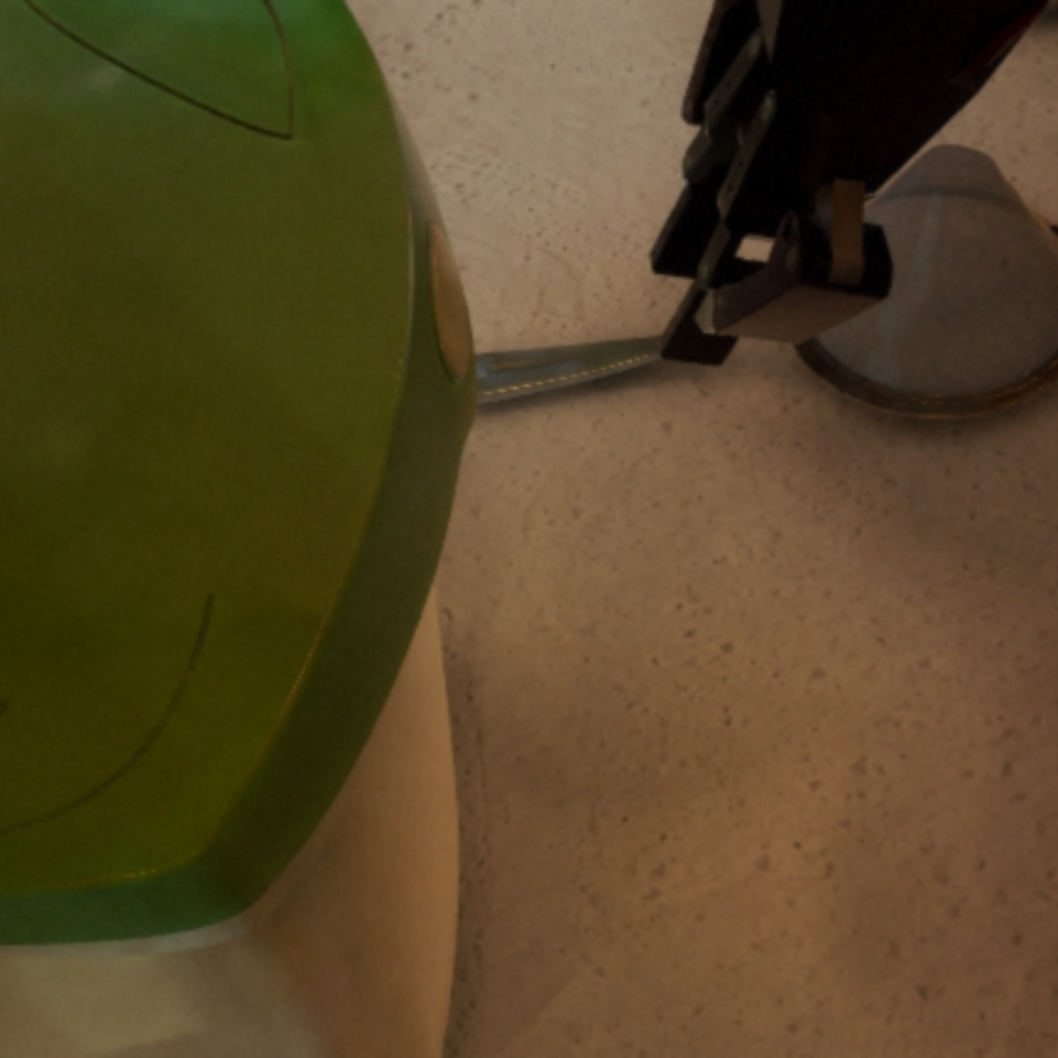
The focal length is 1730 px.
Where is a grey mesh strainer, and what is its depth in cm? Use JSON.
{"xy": [1032, 292], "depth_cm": 53.3}
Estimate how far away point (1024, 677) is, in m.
0.481
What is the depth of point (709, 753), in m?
0.489
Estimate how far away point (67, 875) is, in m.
0.246
